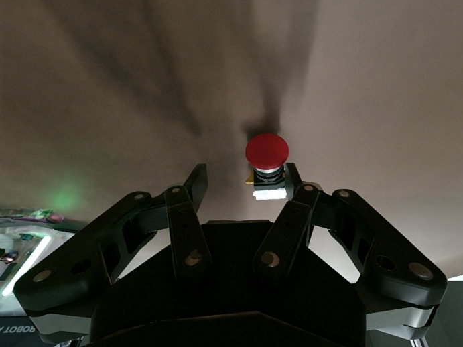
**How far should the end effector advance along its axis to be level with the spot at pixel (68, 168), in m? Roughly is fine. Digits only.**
0.06

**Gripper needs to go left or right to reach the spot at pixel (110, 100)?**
left

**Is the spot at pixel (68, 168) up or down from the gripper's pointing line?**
down

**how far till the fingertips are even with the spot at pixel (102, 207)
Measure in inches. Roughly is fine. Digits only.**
4

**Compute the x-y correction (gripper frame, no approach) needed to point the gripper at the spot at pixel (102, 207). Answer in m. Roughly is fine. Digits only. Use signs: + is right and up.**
[-0.23, -0.11]

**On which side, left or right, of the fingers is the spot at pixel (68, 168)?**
left

